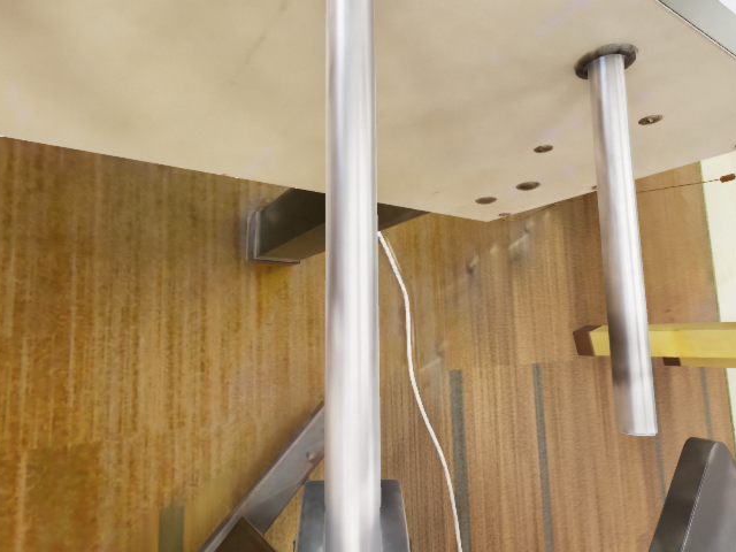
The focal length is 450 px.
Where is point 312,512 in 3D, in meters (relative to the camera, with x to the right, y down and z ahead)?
(-0.015, 0.064, 0.121)

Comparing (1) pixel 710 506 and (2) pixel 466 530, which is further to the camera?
(2) pixel 466 530

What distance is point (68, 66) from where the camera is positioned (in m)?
0.222

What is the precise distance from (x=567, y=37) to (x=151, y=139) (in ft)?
0.862

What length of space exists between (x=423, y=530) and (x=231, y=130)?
112.7 centimetres

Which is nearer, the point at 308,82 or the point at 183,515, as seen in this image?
the point at 308,82

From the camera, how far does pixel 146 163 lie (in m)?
0.871

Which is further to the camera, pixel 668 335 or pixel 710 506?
pixel 668 335

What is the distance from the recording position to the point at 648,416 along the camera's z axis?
0.652ft

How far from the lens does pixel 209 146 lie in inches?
12.65

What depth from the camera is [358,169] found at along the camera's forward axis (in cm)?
13.1

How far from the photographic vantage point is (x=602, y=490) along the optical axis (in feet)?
5.013

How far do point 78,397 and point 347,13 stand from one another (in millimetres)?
854

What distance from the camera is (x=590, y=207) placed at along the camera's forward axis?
66.73 inches

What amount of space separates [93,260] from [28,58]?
680 millimetres

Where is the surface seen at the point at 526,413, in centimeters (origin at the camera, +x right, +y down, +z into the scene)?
(47.5, 41.5, 137.4)

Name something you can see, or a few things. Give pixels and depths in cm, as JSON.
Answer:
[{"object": "foosball rod", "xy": [618, 283], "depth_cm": 20.9}]

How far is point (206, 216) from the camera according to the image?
3.028 ft
